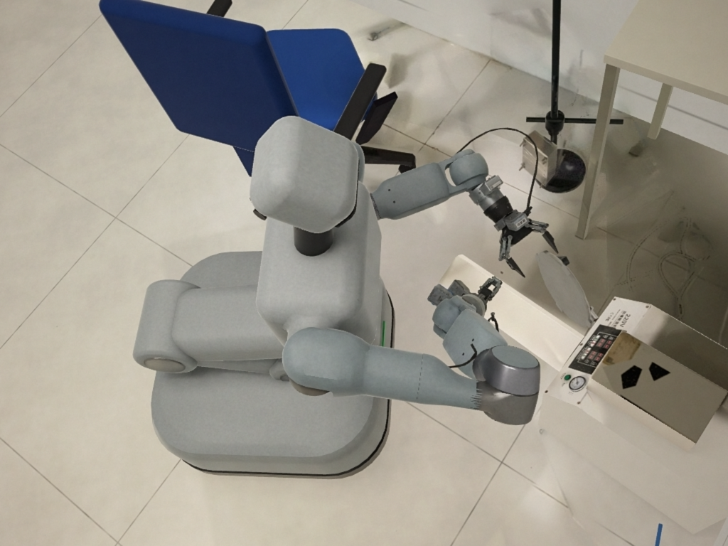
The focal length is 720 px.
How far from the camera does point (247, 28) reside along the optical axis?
1.367 m

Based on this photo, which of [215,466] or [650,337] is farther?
[215,466]

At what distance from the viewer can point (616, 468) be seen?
66.74 inches

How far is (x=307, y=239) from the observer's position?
1243mm

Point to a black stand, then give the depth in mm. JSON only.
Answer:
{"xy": [554, 121], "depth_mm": 1980}

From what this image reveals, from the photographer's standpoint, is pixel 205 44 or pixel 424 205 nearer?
pixel 205 44

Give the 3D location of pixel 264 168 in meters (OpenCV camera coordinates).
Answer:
(-0.146, -0.153, 1.059)

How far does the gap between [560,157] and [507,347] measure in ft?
3.613

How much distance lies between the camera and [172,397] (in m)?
1.804

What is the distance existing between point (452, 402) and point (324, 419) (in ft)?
1.850

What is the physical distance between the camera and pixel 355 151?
1.126 meters

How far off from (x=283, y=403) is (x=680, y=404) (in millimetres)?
885

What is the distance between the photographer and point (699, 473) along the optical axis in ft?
4.719

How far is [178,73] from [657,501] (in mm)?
1469

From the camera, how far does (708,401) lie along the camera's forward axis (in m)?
1.420

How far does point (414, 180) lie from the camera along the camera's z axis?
69.14 inches

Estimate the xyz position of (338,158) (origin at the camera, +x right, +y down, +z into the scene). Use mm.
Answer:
(-40, -174, 1094)

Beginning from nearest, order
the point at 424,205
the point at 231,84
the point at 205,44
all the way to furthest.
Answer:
the point at 205,44 < the point at 231,84 < the point at 424,205
